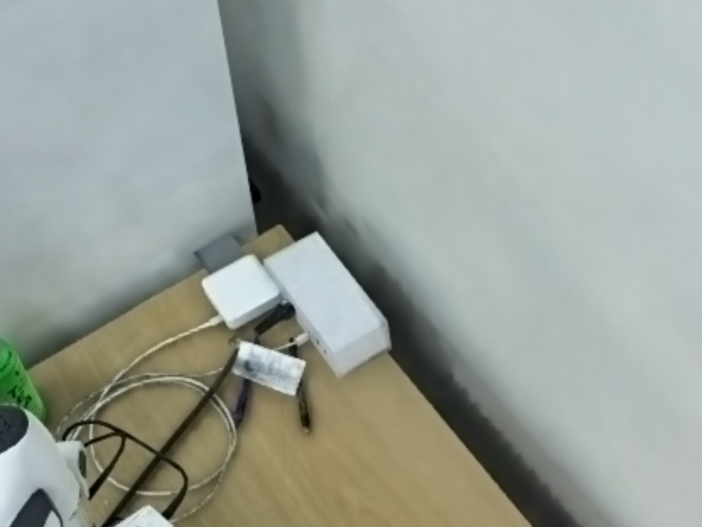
(1) Work out how far the white power adapter at (x=238, y=299) is from the white box at (x=318, y=286). Answer in a sentence.
Solution: The straight-line distance between the white power adapter at (x=238, y=299) and the white box at (x=318, y=286) is 0.11 m.
(2) Say the depth of the white box at (x=318, y=286). Answer in a sentence.
Solution: The white box at (x=318, y=286) is at a depth of 1.59 m.
(3) Camera-to-point (x=415, y=156) range? Answer in a sentence.
Solution: From the look of it, point (x=415, y=156) is 1.45 m from the camera.
